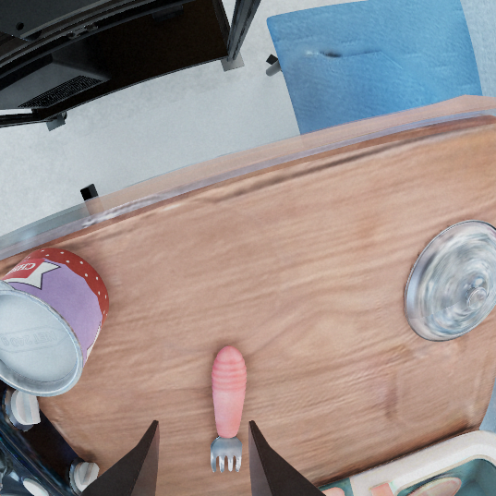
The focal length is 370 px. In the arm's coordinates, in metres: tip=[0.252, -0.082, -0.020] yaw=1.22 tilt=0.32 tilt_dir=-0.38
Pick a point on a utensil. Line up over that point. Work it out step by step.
Utensil: pixel (227, 414)
Spot straight below the gripper: (205, 369)
Error right in the image ≈ 0.015 m
Error up in the image ≈ -0.027 m
Image right, in the arm's axes = (cos(yaw), sin(yaw)) = (cos(1.22), sin(1.22)) = (0.344, 0.939)
Image up, in the arm's axes = (-sin(yaw), cos(yaw)) = (-0.939, 0.344)
Move = error right * image right + error up * image up = 0.015 * (0.344, 0.939) + (-0.027) * (-0.939, 0.344) = (0.031, 0.005) m
Target = tip + move = (0.252, -0.082) + (0.031, 0.005) = (0.283, -0.077) m
Length of the move = sqrt(0.031^2 + 0.005^2) = 0.031 m
Lined up already (within 0.02 m)? 0.031 >= 0.02, so no
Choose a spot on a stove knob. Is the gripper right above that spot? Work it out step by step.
Stove knob: pixel (27, 403)
Spot straight below the gripper: (205, 369)
Error right in the image ≈ -0.129 m
Error up in the image ≈ -0.025 m
Image right, in the arm's axes = (cos(yaw), sin(yaw)) = (cos(1.22), sin(1.22)) = (0.344, 0.939)
Image up, in the arm's axes = (-sin(yaw), cos(yaw)) = (-0.939, 0.344)
Move = error right * image right + error up * image up = -0.129 * (0.344, 0.939) + (-0.025) * (-0.939, 0.344) = (-0.021, -0.130) m
Target = tip + move = (0.252, -0.082) + (-0.021, -0.130) = (0.231, -0.212) m
Length of the move = sqrt((-0.021)^2 + (-0.130)^2) = 0.132 m
Lined up (within 0.02 m)? 0.132 >= 0.02, so no
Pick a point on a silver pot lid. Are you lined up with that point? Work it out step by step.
Silver pot lid: pixel (463, 273)
Spot straight below the gripper: (205, 369)
Error right in the image ≈ 0.164 m
Error up in the image ≈ 0.077 m
Image right, in the arm's axes = (cos(yaw), sin(yaw)) = (cos(1.22), sin(1.22)) = (0.344, 0.939)
Image up, in the arm's axes = (-sin(yaw), cos(yaw)) = (-0.939, 0.344)
Move = error right * image right + error up * image up = 0.164 * (0.344, 0.939) + 0.077 * (-0.939, 0.344) = (-0.016, 0.180) m
Target = tip + move = (0.252, -0.082) + (-0.016, 0.180) = (0.236, 0.098) m
Length of the move = sqrt((-0.016)^2 + 0.180^2) = 0.181 m
Lined up (within 0.02 m)? 0.181 >= 0.02, so no
